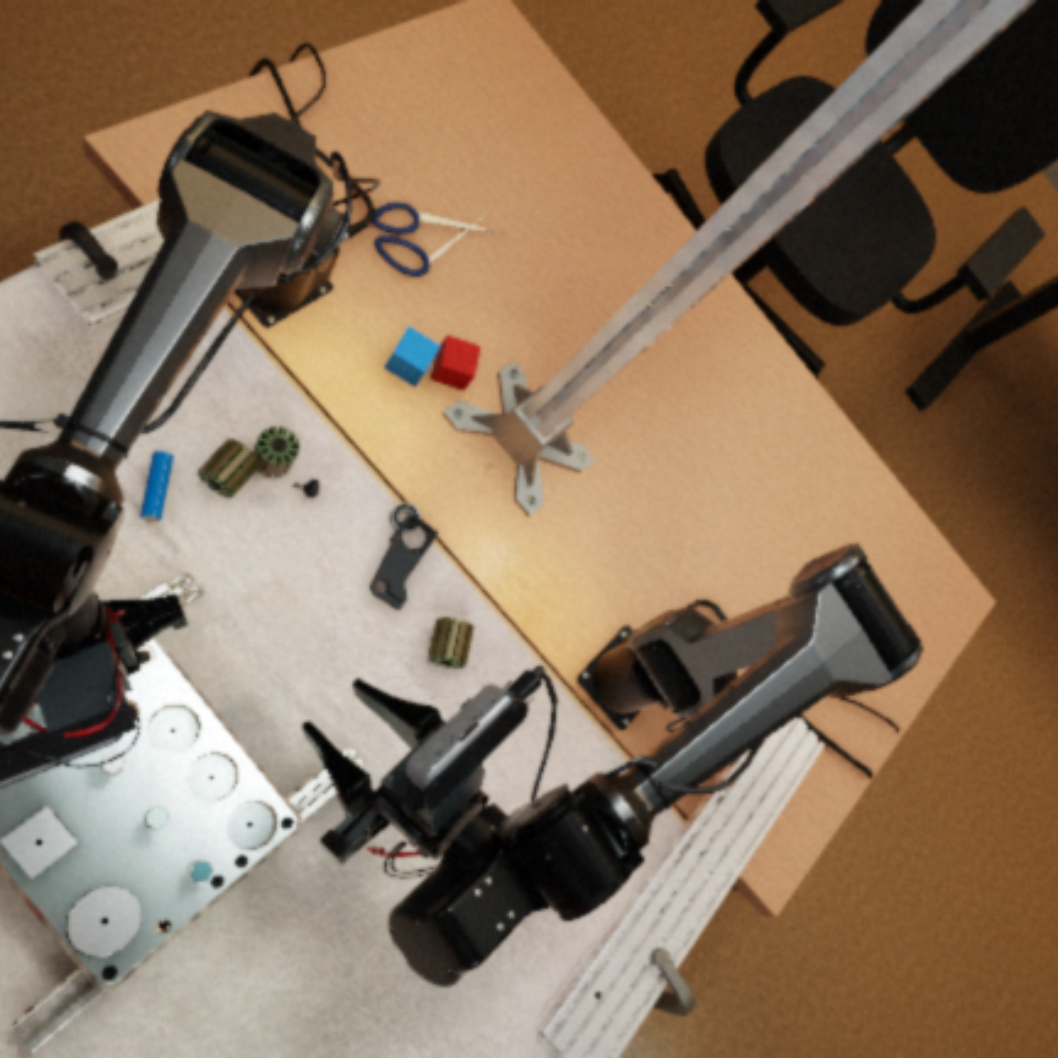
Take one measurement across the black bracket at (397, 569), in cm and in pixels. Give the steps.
Physical span ≈ 9.6 cm
Edges: (382, 602), (422, 519)
Span in the image = √((422 − 382)² + (602 − 519)²) = 92 px
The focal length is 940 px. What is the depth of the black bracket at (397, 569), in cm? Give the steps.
Depth = focal length × physical span / span in the image = 940 × 9.6 / 92 = 98.1 cm
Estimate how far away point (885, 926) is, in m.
2.03
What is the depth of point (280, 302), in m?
0.98
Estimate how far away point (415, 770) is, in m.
0.61
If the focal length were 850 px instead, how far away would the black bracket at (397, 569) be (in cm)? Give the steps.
Depth = focal length × physical span / span in the image = 850 × 9.6 / 92 = 88.7 cm
